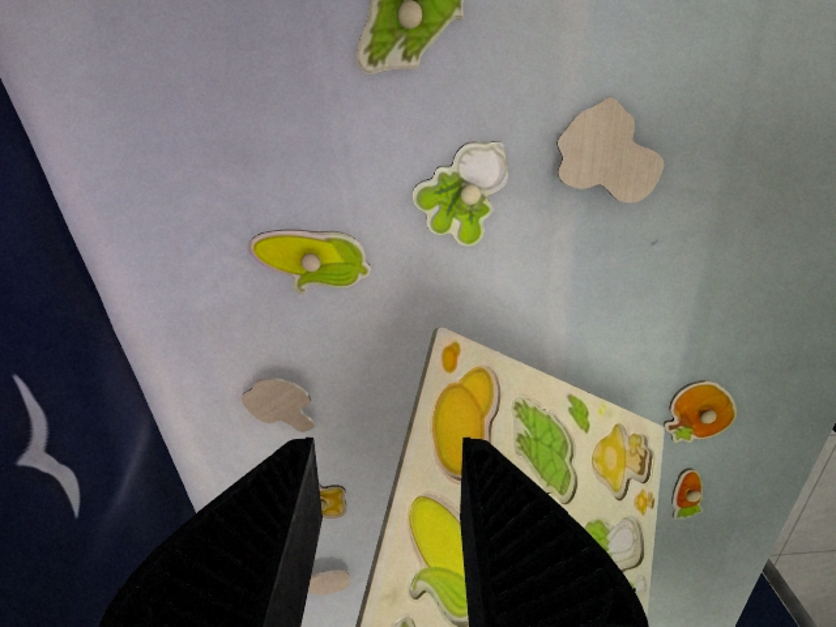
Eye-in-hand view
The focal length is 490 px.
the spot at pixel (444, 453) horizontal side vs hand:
Right
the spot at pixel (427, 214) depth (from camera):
33 cm
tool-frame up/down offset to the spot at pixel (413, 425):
Down: 10 cm
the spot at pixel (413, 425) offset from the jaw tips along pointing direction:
13 cm
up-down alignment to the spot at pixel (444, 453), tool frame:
Down: 12 cm
